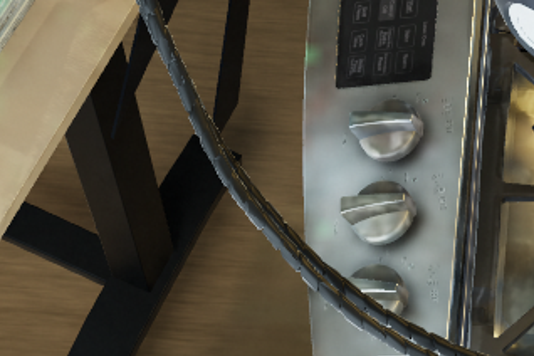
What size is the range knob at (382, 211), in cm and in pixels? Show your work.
Actual size ≈ 5.3 cm
Edge pixels: (351, 226), (413, 198)
Apparent size = sqrt((413 - 351)^2 + (226 - 198)^2) = 68 px
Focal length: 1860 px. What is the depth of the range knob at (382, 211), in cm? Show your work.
Depth = focal length * actual size / apparent size = 1860 * 5.3 / 68 = 145.0 cm
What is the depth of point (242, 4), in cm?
192.0
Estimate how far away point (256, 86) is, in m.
2.492
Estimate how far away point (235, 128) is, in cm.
247.0
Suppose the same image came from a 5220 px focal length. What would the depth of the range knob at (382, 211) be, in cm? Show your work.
Depth = focal length * actual size / apparent size = 5220 * 5.3 / 68 = 406.9 cm
